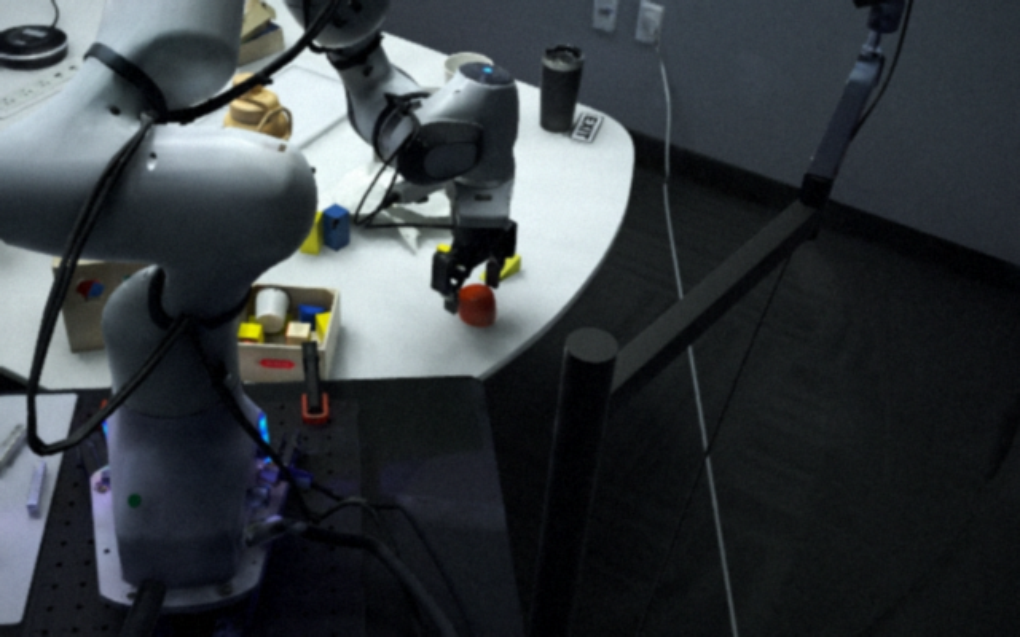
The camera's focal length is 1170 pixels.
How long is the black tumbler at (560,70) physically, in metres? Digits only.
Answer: 0.16
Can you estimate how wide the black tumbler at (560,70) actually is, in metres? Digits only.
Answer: 0.07
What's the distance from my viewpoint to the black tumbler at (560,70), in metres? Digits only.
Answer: 1.99
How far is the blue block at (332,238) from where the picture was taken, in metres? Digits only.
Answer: 1.75
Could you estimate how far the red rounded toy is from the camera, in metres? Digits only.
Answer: 1.63
